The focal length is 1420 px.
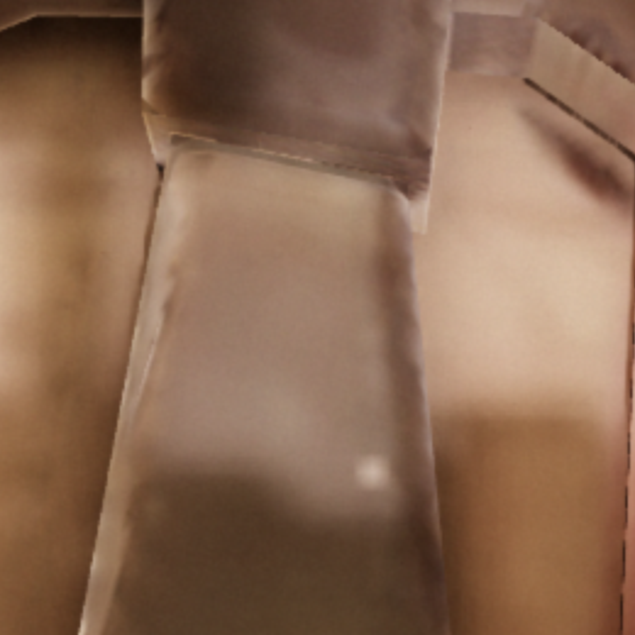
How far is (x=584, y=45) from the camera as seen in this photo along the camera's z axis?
0.576 ft

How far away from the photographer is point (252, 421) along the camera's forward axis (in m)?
0.152

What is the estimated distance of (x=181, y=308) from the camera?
15.7 cm

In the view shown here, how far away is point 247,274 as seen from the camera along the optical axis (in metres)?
0.159

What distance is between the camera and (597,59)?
0.175 m

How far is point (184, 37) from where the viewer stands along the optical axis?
17.1 centimetres

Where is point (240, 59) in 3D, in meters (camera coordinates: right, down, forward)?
(-0.009, -0.030, 0.169)

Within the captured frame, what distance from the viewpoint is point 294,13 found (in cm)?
17.2

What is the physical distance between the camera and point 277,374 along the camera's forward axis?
0.154 m

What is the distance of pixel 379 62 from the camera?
0.555 feet
